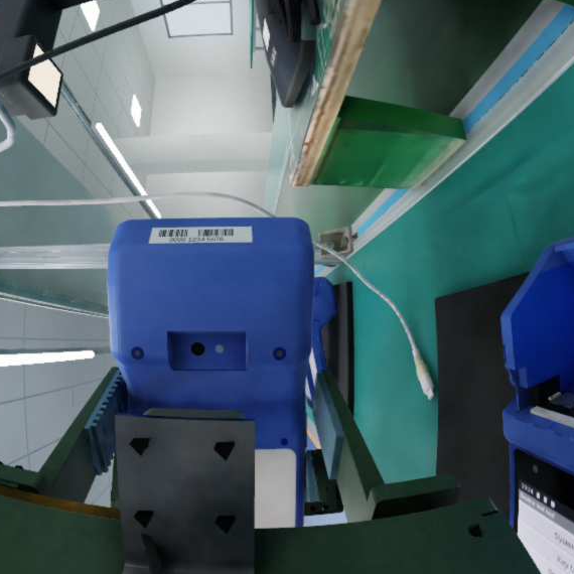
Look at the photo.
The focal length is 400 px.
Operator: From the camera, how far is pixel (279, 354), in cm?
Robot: 13.6 cm
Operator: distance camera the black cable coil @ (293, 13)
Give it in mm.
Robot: 158 mm
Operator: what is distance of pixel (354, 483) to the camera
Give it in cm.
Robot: 11.5 cm
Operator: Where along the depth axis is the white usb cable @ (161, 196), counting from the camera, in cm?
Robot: 24.6 cm
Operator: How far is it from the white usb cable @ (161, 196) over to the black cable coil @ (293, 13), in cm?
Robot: 14.4 cm
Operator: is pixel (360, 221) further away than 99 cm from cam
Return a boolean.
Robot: false
